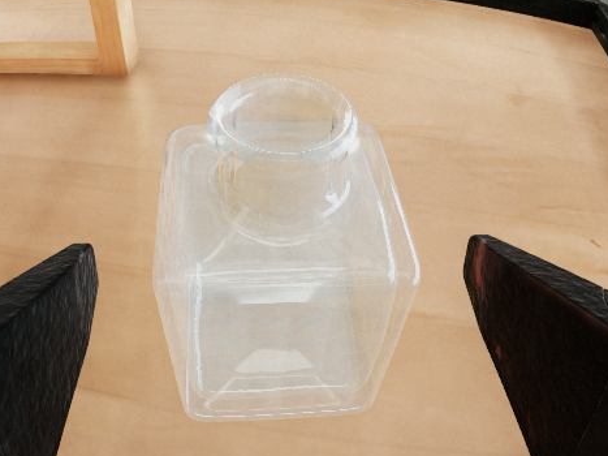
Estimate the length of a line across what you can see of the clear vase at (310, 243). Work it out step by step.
True size: about 5.2 cm
Opposite edges: (153, 253), (412, 238)
Apparent size = sqrt((412 - 153)^2 + (253 - 238)^2) = 259 px
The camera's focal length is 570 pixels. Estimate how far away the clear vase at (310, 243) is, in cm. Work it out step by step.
Distance = focal length * true size / apparent size = 570 * 5.2 / 259 = 11.4 cm
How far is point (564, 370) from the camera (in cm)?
8.0
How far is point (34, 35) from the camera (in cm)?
30.7
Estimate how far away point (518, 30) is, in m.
0.304
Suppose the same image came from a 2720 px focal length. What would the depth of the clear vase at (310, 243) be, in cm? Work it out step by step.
Distance = focal length * true size / apparent size = 2720 * 5.2 / 259 = 54.6 cm
